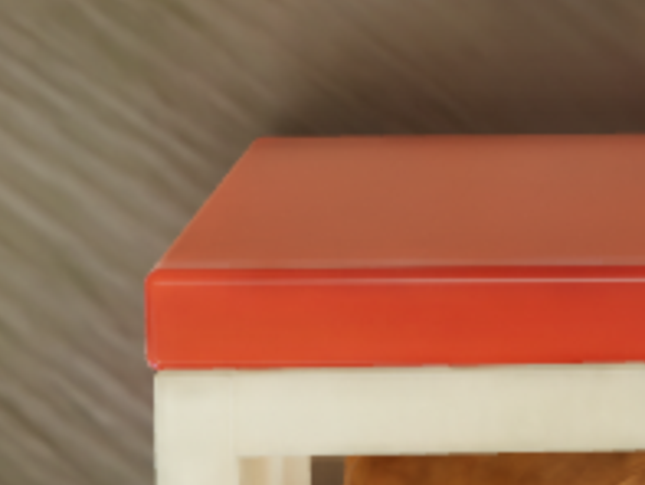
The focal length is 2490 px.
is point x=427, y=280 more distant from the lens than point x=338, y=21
No.
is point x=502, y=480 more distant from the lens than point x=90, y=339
No.
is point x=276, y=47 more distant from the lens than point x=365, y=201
Yes.
